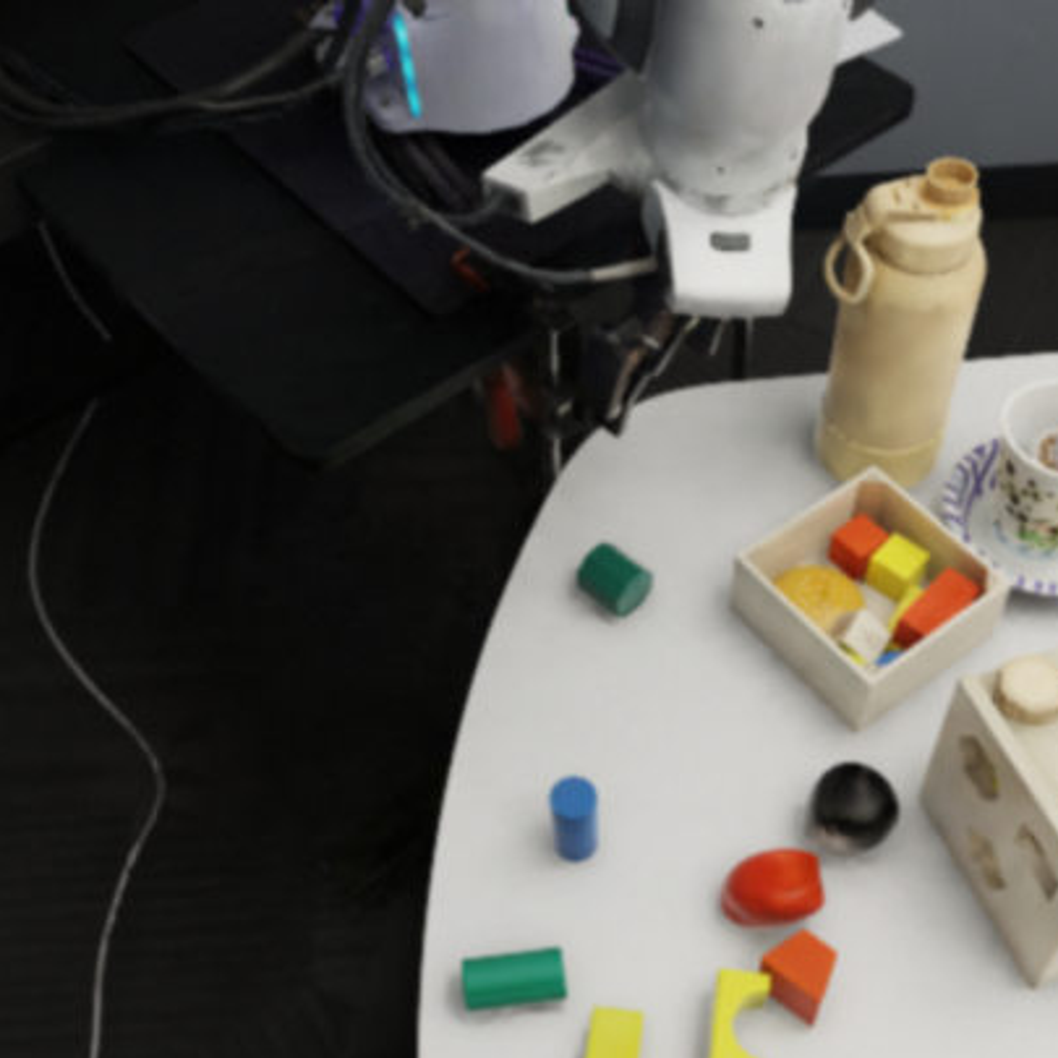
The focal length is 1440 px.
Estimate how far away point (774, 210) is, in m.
0.745
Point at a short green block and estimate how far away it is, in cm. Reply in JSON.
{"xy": [615, 568], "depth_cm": 100.0}
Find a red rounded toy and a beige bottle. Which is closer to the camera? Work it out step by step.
Red rounded toy: at (774, 884), depth: about 84.7 cm
Beige bottle: at (894, 346), depth: about 96.2 cm
Comparison: 84.7 < 96.2
Closer to the camera: red rounded toy
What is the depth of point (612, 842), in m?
0.916
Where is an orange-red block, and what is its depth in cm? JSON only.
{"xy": [805, 973], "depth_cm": 81.8}
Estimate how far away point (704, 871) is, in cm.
90.2
